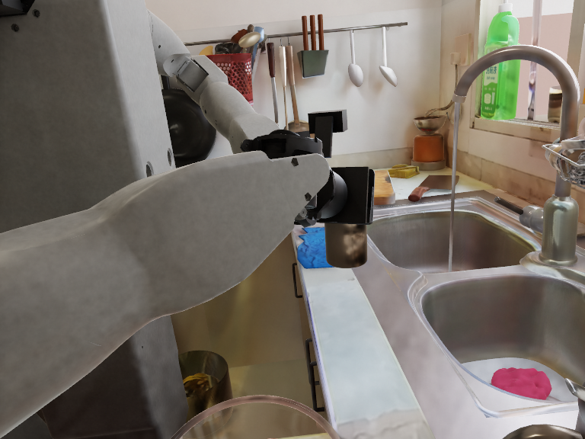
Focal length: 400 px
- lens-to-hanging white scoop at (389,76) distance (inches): 52.4
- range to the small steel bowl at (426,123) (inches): 52.9
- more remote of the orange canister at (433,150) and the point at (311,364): orange canister at (433,150)
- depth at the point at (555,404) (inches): 15.6
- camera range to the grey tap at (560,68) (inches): 23.7
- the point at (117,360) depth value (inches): 22.1
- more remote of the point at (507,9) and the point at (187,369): point at (187,369)
